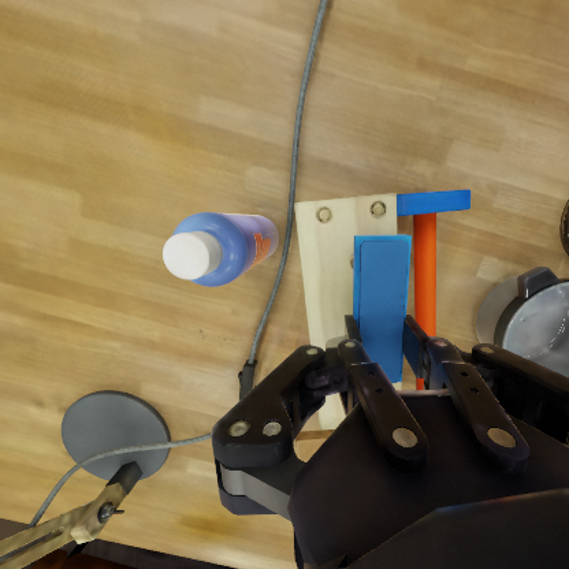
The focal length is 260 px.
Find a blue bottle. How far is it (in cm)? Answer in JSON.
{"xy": [233, 229], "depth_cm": 16.4}
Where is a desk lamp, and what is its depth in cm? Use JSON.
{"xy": [85, 528], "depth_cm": 28.7}
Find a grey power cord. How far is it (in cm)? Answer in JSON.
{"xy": [249, 380], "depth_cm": 32.1}
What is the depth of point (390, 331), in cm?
15.4
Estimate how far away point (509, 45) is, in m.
0.26
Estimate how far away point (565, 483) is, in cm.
6.1
